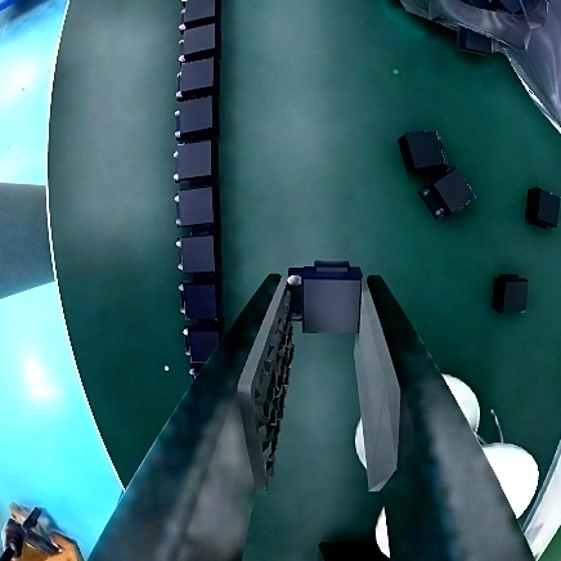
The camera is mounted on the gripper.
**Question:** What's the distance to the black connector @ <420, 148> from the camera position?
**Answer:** about 11.4 centimeters

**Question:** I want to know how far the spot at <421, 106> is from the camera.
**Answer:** about 12.1 centimeters

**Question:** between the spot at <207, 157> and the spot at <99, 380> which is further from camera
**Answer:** the spot at <99, 380>

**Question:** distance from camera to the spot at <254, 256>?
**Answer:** about 13.7 centimeters

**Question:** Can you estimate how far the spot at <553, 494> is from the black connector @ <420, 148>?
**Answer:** about 26.0 centimeters

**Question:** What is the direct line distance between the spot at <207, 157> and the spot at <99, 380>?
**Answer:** about 12.6 centimeters

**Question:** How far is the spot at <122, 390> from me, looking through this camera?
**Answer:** about 15.3 centimeters

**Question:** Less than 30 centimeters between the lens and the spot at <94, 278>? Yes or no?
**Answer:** yes

